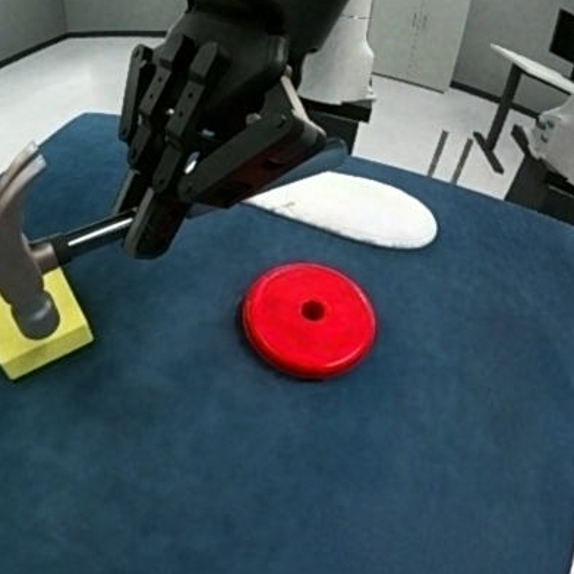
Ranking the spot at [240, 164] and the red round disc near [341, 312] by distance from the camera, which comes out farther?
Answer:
The red round disc near [341, 312]
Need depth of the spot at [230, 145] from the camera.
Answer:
0.129 meters
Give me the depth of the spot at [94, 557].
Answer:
0.146 meters
